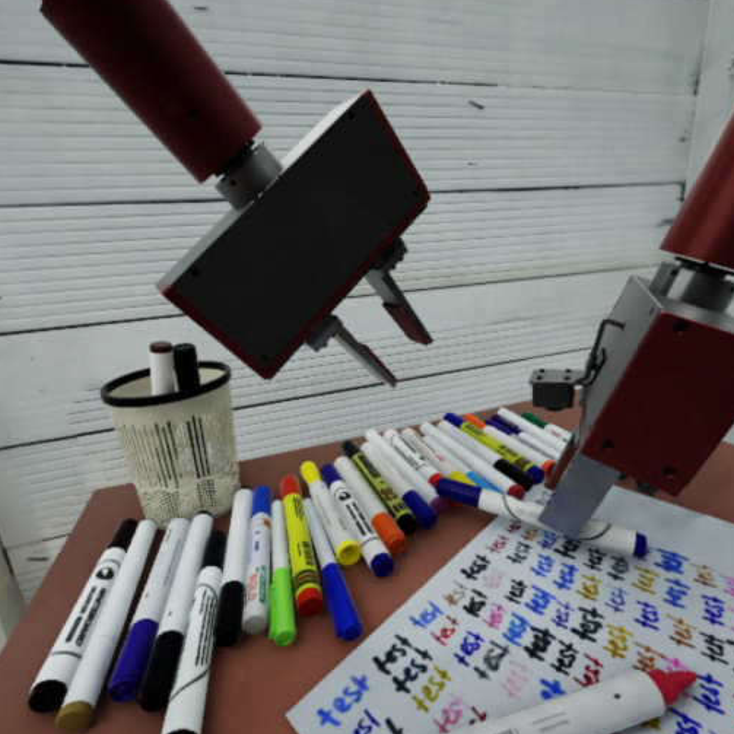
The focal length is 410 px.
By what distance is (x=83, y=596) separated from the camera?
10.13 inches

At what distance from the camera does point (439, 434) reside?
1.452 ft

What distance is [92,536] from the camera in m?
0.340

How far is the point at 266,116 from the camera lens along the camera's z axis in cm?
55.4

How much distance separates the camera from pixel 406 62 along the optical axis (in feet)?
1.934

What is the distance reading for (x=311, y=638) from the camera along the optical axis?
0.774ft

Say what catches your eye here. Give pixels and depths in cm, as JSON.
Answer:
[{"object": "cream pen cup", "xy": [133, 413], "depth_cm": 30.4}, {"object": "white marker", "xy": [625, 546], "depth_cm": 26.9}, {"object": "slim marker", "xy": [334, 593], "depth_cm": 25.1}, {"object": "whiteboard marker", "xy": [385, 565], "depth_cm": 27.2}]

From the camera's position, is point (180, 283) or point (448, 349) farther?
point (448, 349)

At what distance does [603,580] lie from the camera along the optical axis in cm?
25.8

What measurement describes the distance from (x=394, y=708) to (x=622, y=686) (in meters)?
0.103

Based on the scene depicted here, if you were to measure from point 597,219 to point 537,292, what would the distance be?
174 millimetres

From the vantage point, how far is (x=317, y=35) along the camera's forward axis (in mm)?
548

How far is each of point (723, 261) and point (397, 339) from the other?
1.680 ft

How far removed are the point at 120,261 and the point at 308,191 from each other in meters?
0.435

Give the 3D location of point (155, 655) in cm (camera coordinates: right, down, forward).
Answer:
(-11.1, 15.1, 21.6)

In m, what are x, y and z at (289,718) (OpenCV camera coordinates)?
(-0.036, 0.166, 0.194)

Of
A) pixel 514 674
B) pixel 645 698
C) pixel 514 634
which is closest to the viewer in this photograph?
pixel 645 698

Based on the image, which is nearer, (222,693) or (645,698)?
(645,698)
